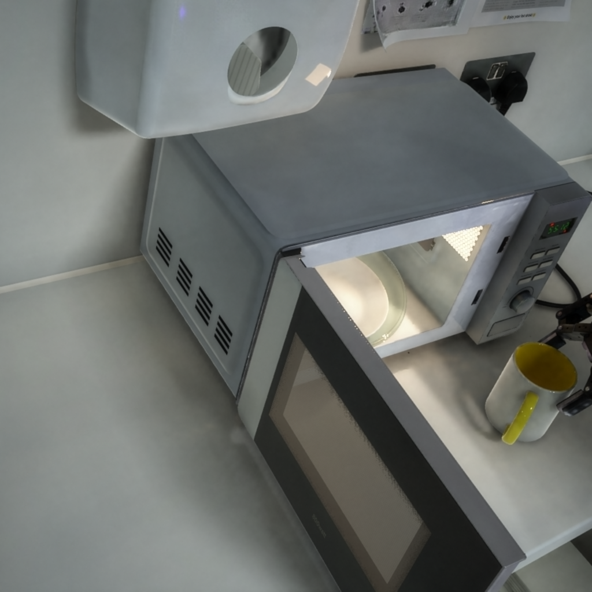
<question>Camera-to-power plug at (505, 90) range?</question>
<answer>About 1.369 meters.</answer>
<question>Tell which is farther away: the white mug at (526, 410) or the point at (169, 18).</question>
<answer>It's the white mug at (526, 410).</answer>
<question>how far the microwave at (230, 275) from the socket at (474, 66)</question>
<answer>Straight line: 0.570 meters.</answer>
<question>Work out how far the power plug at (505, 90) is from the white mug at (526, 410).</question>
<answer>Just about 0.552 meters.</answer>
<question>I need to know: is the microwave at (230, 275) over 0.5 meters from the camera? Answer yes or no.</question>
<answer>Yes.</answer>
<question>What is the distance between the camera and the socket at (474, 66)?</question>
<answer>It's 1.313 meters away.</answer>
